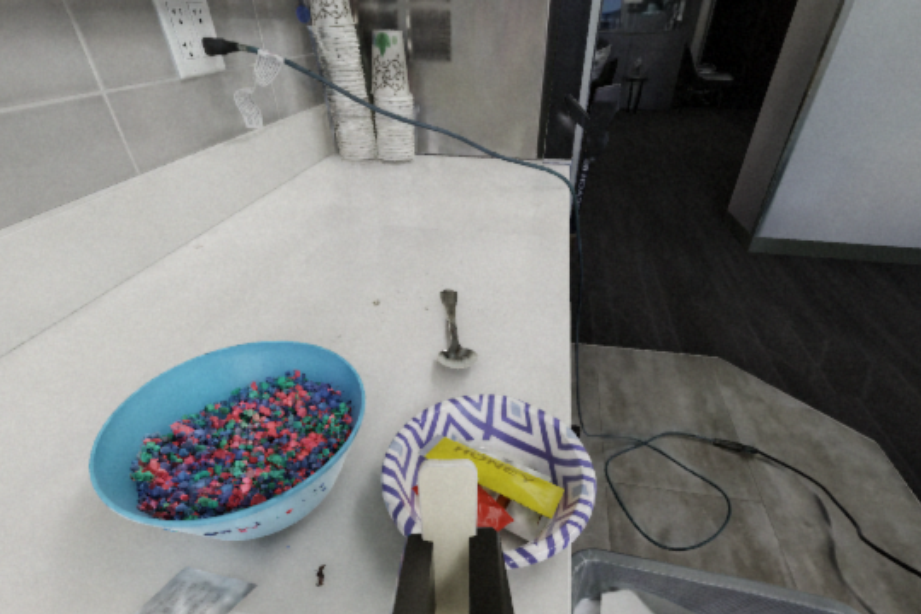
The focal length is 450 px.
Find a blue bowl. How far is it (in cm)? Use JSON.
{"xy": [186, 398], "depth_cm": 36.2}
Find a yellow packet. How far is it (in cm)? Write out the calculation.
Position in the image: (507, 476)
Edge pixels: (430, 441), (557, 504)
Apparent span = √((557 - 430)² + (504 - 441)²) = 142 px
Real span ≈ 10.6 cm
Distance from the camera = focal length · real span / apparent span = 450 · 10.6 / 142 = 33.6 cm
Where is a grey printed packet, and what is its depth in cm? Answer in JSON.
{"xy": [190, 602], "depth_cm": 27.7}
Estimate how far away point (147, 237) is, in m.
0.630
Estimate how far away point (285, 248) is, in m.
0.690
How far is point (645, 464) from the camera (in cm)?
146.6
